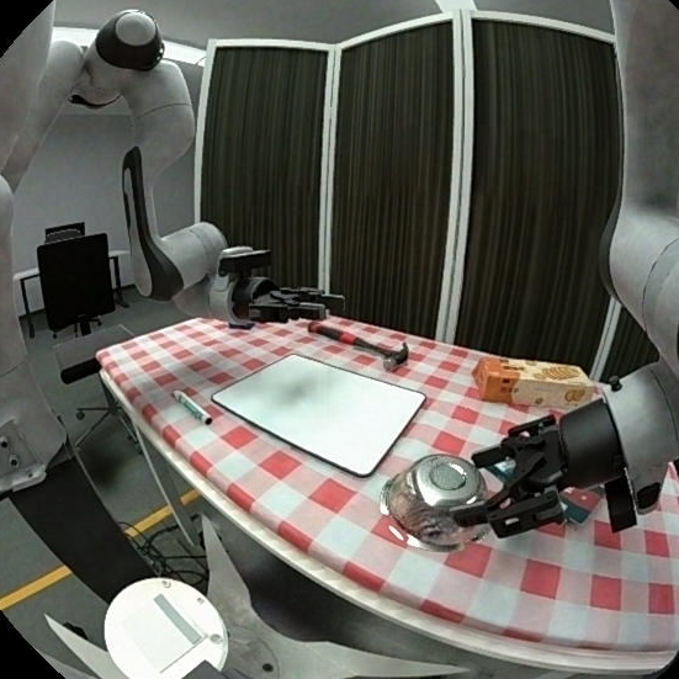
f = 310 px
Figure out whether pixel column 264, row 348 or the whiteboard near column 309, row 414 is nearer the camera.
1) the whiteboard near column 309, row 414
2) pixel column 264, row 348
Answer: 1
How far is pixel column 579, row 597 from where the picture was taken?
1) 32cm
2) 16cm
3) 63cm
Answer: 2
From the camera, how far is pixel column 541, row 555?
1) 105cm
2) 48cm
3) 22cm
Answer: 3
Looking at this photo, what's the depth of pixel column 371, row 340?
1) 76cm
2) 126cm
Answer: 1
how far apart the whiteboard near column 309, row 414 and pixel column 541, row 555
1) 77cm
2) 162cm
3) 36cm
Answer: 3
